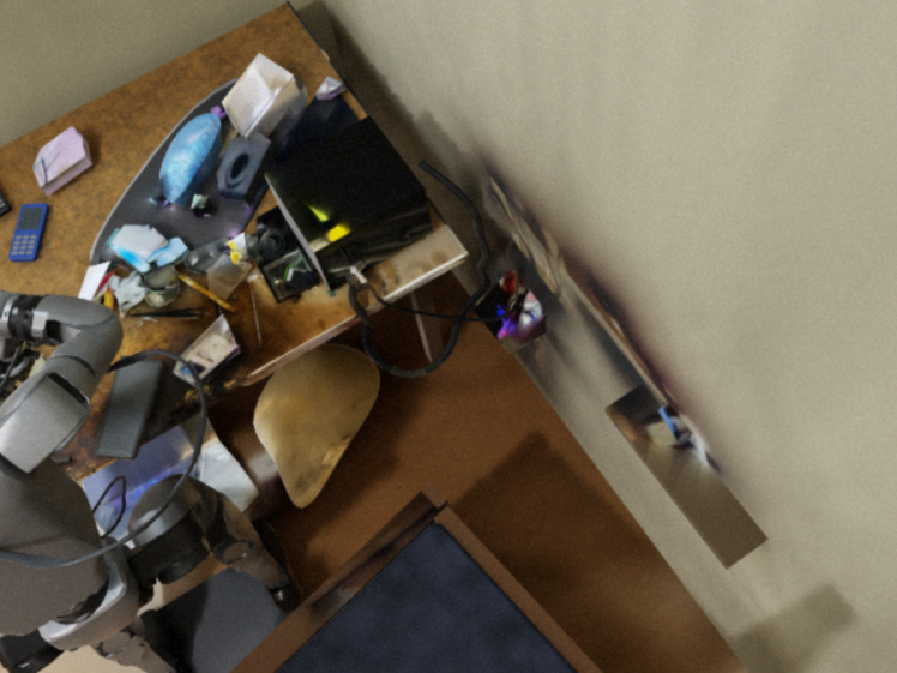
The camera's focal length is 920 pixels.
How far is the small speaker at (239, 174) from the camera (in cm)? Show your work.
Actual size ≈ 13.8 cm
Edge pixels: (224, 205), (260, 134)
Size in the image = √((260 − 224)² + (205 − 134)²) = 80 px
Distance from the camera = focal length × actual size ÷ size in the image = 920 × 13.8 ÷ 80 = 158.7 cm
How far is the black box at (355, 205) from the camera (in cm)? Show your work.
Actual size ≈ 20.7 cm
Edge pixels: (299, 241), (412, 170)
Size in the image = √((412 − 299)² + (241 − 170)²) = 133 px
Distance from the camera = focal length × actual size ÷ size in the image = 920 × 20.7 ÷ 133 = 143.2 cm
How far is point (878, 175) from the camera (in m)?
0.67
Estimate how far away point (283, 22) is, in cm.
177.9
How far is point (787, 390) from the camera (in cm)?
98.7
